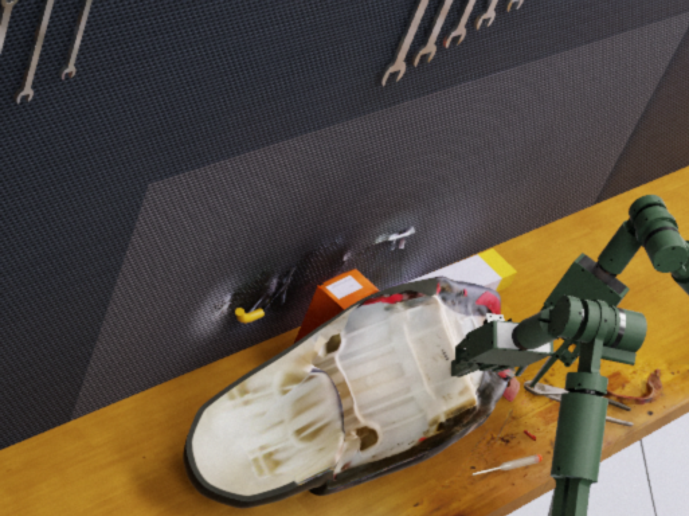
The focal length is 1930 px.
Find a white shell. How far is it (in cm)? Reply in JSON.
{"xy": [378, 417], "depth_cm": 277.9}
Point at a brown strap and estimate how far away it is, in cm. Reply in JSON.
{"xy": [654, 378], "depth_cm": 321.6}
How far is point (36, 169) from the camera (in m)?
2.241
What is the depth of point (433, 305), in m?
2.842
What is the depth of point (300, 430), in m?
2.717
